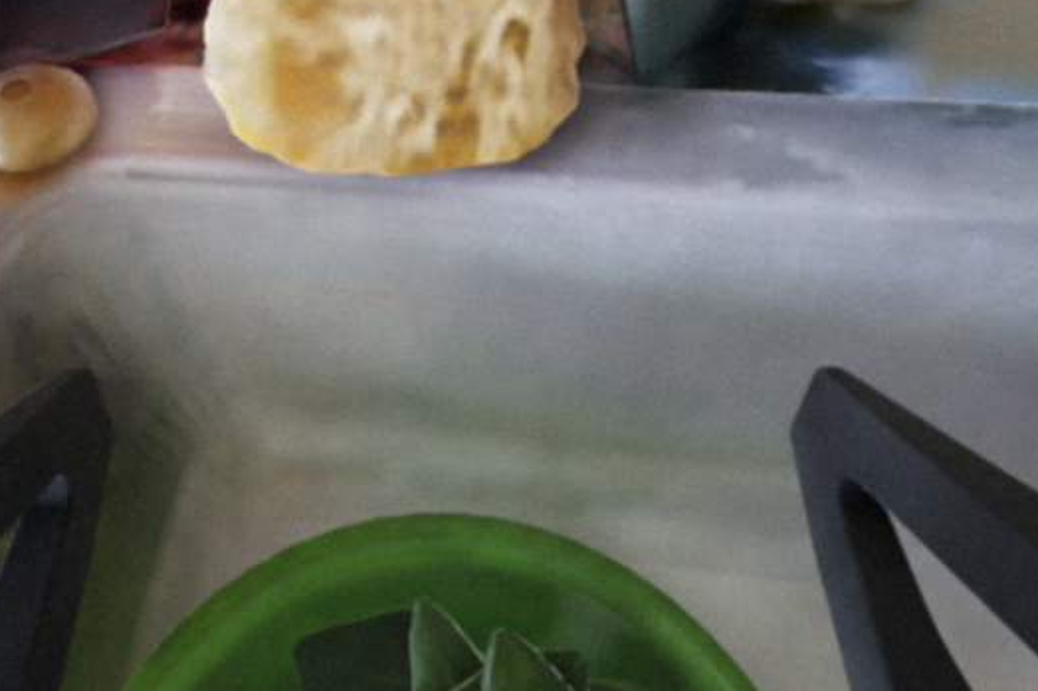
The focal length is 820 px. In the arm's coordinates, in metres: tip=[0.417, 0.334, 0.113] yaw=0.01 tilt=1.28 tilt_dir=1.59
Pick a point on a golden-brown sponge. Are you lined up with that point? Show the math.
Golden-brown sponge: pixel (452, 40)
Going straight down, the gripper lands at: (462, 611)
Offset right in the picture ≈ 0.001 m
Offset up in the picture ≈ 0.081 m
Picture right, in the arm's axes = (cos(yaw), sin(yaw)) = (cos(0.01), sin(0.01)) = (1.000, 0.010)
Picture up, in the arm's axes = (-sin(yaw), cos(yaw)) = (-0.010, 1.000)
Move = offset right × picture right + offset up × picture up = 0.001 × (1.000, 0.010) + 0.081 × (-0.010, 1.000) = (0.000, 0.081) m
Target = tip + move = (0.417, 0.334) + (0.000, 0.081) = (0.417, 0.415) m
Distance to move = √(0.000² + 0.081²) = 0.081 m
Lined up (within 0.02 m)? 0.081 ≥ 0.02, so no
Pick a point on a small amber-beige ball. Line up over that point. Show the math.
Small amber-beige ball: pixel (50, 127)
Going straight down, the gripper lands at: (462, 611)
Offset right in the picture ≈ -0.099 m
Offset up in the picture ≈ 0.096 m
Picture right, in the arm's axes = (cos(yaw), sin(yaw)) = (cos(0.01), sin(0.01)) = (1.000, 0.010)
Picture up, in the arm's axes = (-sin(yaw), cos(yaw)) = (-0.010, 1.000)
Move = offset right × picture right + offset up × picture up = -0.099 × (1.000, 0.010) + 0.096 × (-0.010, 1.000) = (-0.100, 0.095) m
Target = tip + move = (0.417, 0.334) + (-0.100, 0.095) = (0.317, 0.429) m
Distance to move = √((-0.100)² + 0.095²) = 0.138 m
Lined up before the move (within 0.02 m)? 0.138 ≥ 0.02, so no
